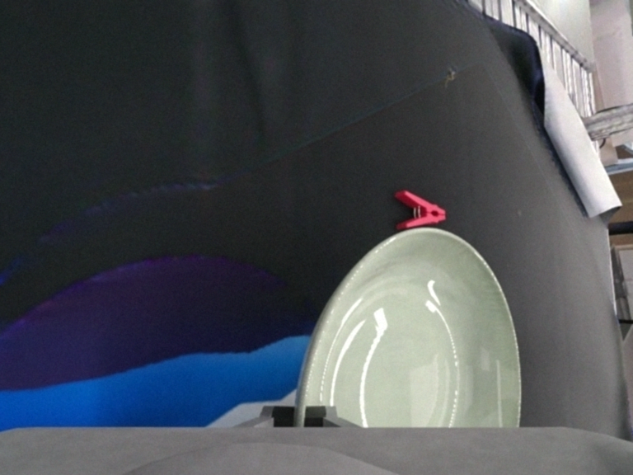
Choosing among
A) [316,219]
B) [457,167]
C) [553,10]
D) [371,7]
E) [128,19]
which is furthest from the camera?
[553,10]

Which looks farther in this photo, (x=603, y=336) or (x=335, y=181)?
(x=603, y=336)

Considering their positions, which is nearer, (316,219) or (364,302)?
(364,302)

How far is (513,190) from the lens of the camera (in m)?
0.427

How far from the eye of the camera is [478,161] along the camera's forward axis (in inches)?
15.16

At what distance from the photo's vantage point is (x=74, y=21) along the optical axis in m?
0.173

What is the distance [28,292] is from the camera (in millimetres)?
153

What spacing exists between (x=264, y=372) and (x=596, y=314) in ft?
1.890

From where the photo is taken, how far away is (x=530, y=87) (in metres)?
0.471

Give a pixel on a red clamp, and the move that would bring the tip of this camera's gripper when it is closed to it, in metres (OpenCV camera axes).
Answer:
(433, 214), offset (0.113, -0.107, 0.155)

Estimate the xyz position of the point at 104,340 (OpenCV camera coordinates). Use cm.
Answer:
(-10.1, 4.9, 16.8)

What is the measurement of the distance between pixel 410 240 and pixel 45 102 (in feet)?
0.648

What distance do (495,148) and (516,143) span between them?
5.5cm

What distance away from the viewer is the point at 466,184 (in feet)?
1.201

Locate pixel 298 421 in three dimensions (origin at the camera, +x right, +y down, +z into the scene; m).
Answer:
(-0.007, 0.076, 0.145)

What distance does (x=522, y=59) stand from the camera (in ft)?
1.498

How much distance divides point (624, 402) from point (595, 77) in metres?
0.760

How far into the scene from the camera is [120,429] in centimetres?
11.4
